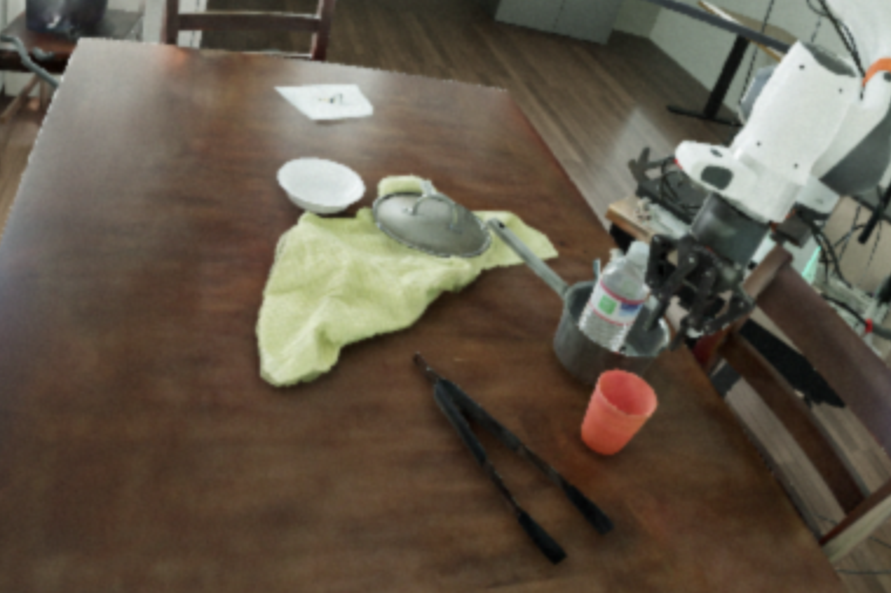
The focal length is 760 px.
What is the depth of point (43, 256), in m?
0.844
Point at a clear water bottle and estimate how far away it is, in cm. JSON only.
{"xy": [608, 326], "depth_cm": 95.0}
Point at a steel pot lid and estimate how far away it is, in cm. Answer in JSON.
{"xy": [395, 212], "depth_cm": 115.8}
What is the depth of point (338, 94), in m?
1.467
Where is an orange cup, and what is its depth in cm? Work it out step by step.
Position in the image: (599, 434)
Edges: (603, 454), (633, 375)
Size in pixels = sqrt((633 - 603)^2 + (454 - 375)^2) = 85 px
Actual size ≈ 10.3 cm
Depth = focal length * actual size / size in pixels = 760 * 10.3 / 85 = 92.1 cm
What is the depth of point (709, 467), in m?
0.939
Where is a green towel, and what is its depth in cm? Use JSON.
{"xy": [343, 298], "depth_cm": 95.3}
